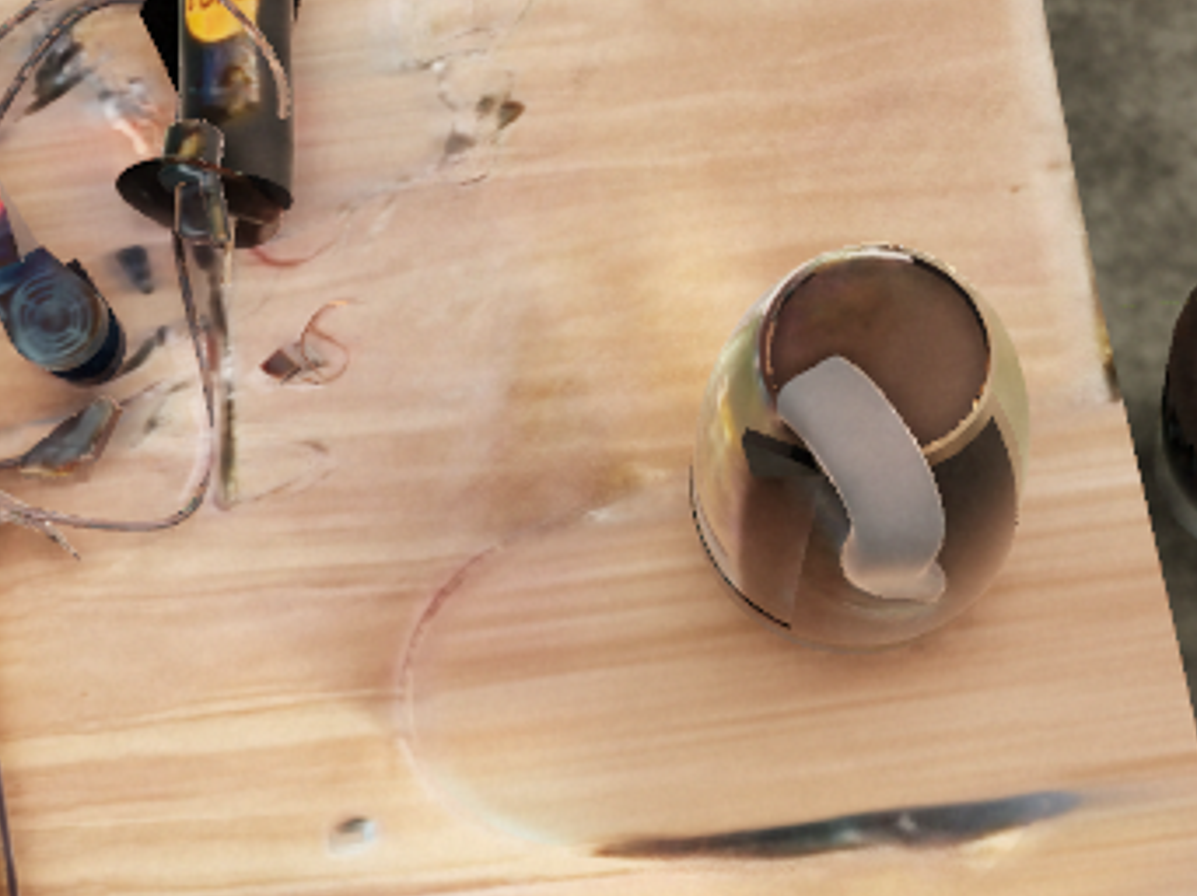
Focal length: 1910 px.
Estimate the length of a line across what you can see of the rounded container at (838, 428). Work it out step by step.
Physical span ≈ 14.1 cm
Edges: (693, 449), (1029, 449)
Span in the image = 1029 − 693 = 336 px
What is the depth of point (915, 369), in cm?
73.7
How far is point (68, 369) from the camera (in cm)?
94.2
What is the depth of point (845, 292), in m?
0.751
